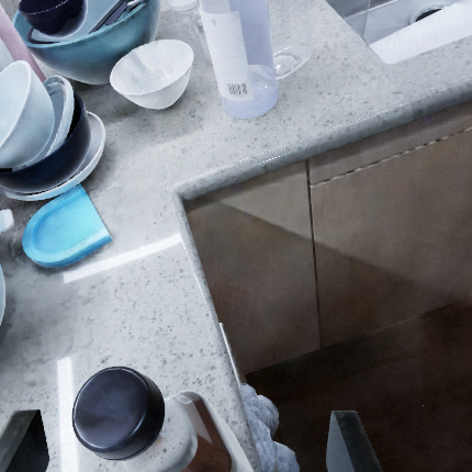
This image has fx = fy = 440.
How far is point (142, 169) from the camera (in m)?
0.615
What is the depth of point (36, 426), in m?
0.128
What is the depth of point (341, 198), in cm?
71.6
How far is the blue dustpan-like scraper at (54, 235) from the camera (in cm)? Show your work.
True span ≈ 10.3 cm
Edge pixels: (26, 253), (96, 211)
Apparent span = √((96 − 26)² + (253 − 211)²) = 82 px
Distance = focal length × true span / apparent span = 440 × 10.3 / 82 = 55.3 cm
